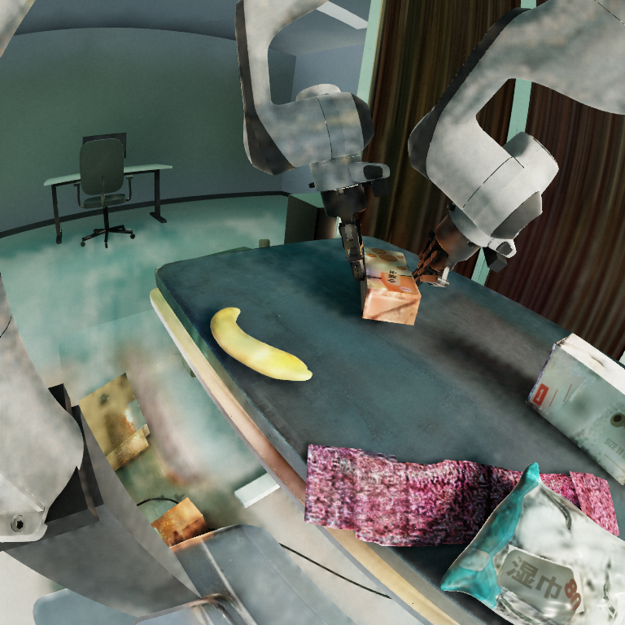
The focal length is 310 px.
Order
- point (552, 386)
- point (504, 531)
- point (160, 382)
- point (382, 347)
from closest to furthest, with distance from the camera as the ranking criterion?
point (504, 531) → point (552, 386) → point (382, 347) → point (160, 382)

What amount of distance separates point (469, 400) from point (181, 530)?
78.6 cm

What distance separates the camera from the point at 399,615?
0.570 m

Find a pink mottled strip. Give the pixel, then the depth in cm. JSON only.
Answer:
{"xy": [455, 481], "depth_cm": 26.3}

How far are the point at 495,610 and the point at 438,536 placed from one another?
0.090 m

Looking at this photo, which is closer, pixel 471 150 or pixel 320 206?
pixel 471 150

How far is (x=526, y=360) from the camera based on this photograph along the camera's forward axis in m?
0.475

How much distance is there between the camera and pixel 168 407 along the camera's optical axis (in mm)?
1186

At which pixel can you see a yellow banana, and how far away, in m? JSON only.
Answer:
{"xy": [272, 356], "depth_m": 0.370}

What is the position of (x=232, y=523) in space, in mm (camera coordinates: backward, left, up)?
(-807, 250, -660)

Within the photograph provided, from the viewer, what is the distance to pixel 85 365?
4.222 ft

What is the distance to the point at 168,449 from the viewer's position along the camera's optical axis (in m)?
1.007

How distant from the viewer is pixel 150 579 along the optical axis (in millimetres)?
299

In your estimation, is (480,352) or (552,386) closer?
(552,386)

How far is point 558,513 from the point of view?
18.3 cm

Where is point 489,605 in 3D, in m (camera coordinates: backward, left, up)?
(-0.135, -0.133, -0.220)

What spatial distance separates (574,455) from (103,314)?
2205 millimetres

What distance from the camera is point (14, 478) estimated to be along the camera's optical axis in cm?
13.0

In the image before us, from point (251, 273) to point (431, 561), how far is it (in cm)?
59.3
